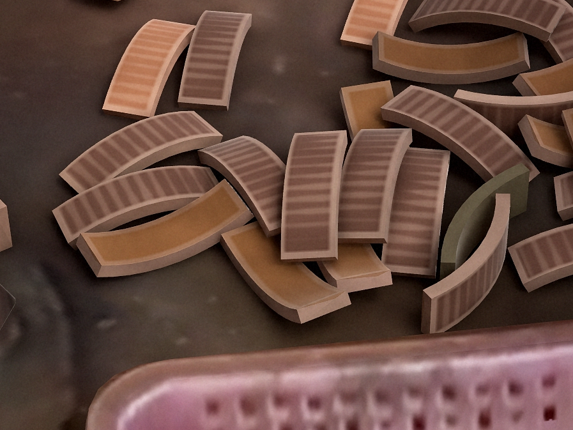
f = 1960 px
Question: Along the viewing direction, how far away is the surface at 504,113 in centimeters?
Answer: 80.3 cm

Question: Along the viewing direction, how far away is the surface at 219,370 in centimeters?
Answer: 63.5 cm

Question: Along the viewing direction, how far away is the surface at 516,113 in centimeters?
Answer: 80.3 cm

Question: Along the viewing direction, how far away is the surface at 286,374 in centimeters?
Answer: 63.6 cm

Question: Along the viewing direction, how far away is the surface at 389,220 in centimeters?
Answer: 75.7 cm

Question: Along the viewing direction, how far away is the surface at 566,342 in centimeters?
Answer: 64.3 cm

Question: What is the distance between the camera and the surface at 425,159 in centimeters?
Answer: 78.4 cm

